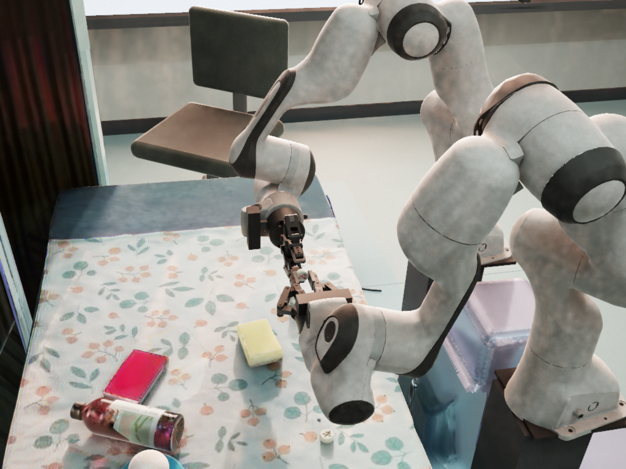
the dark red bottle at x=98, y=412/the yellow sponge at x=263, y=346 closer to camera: The dark red bottle.
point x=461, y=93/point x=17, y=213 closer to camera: Point x=461, y=93.
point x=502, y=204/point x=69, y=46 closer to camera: Point x=502, y=204.
